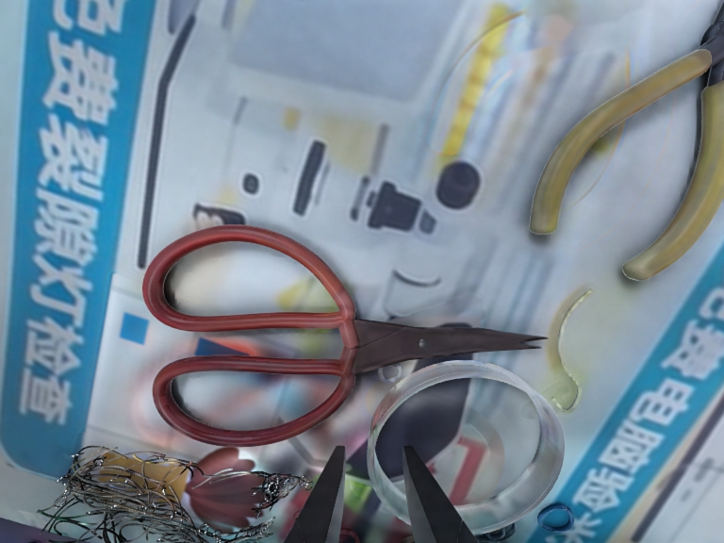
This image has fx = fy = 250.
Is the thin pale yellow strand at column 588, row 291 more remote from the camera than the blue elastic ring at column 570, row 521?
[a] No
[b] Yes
[a]
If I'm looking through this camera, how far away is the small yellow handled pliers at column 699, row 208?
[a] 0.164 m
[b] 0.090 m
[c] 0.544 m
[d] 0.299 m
[b]
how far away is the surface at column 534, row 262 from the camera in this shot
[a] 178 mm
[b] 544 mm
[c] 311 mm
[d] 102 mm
[d]
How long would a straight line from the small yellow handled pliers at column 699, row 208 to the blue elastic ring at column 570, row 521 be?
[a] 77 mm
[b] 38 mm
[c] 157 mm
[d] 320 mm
[c]
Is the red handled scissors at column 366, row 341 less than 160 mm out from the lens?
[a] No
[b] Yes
[b]
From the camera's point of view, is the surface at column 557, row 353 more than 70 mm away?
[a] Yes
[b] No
[a]
